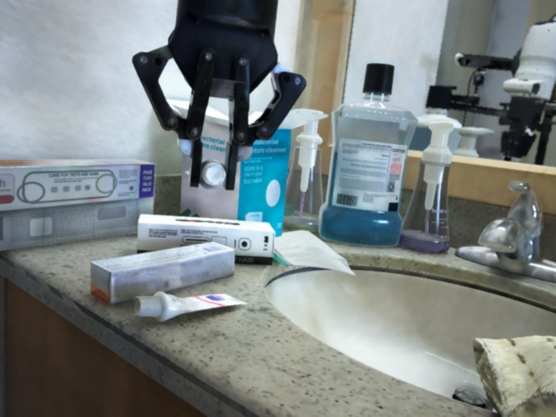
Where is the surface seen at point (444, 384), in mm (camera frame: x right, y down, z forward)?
(216, 229, 604)

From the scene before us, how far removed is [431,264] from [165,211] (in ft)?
1.31

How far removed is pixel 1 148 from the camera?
0.54 m

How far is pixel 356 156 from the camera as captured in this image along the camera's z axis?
2.207ft

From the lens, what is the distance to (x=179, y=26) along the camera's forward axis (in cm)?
34.0

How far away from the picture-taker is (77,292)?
1.353 feet

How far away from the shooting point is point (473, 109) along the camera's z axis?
0.72m

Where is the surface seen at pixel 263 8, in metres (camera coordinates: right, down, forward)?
(-0.011, -0.142, 0.329)

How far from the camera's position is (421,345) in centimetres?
65.8

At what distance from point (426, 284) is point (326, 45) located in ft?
1.55

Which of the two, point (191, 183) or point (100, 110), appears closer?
point (191, 183)

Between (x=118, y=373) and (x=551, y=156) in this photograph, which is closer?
(x=118, y=373)

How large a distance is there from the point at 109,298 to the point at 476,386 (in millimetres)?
481

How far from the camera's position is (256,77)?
1.185 ft

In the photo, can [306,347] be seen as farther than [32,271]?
No

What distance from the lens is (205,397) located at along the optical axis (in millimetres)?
301

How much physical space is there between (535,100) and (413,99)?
184mm
